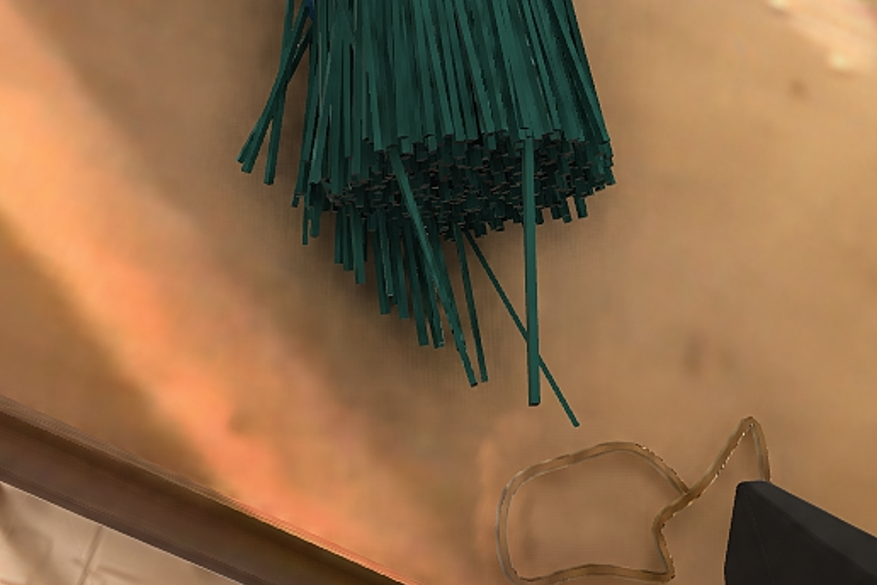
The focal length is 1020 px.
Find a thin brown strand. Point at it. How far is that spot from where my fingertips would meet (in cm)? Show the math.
Where the fingertips would meet: at (366, 561), depth ≈ 11.2 cm
Thin brown strand: at (706, 482), depth ≈ 15.9 cm
Forward = object depth − fingertip depth = 15.9 − 11.2 = 4.7 cm
Right of the fingertips ≈ 5.3 cm
Down from the fingertips ≈ 0.3 cm
Total distance = √(forward² + right² + down²) = √(4.7² + 5.3² + 0.3²) = 7.1 cm
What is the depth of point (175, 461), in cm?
15.2
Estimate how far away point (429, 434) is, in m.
0.158
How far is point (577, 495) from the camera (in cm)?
15.8
